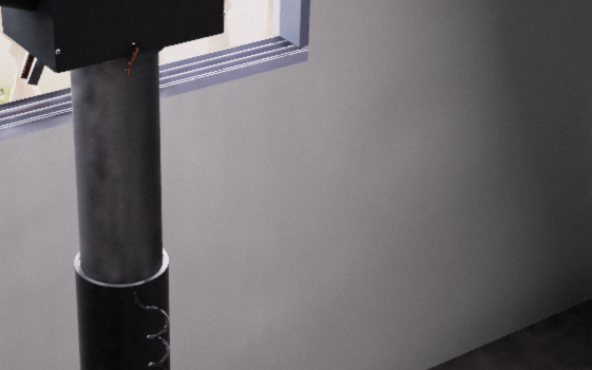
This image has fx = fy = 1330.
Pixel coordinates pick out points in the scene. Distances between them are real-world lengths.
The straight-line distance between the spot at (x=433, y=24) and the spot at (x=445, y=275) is 0.7 m.
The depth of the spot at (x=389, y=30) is 3.0 m.
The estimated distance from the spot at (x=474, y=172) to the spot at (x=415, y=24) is 0.5 m.
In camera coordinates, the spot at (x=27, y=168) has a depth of 2.6 m.
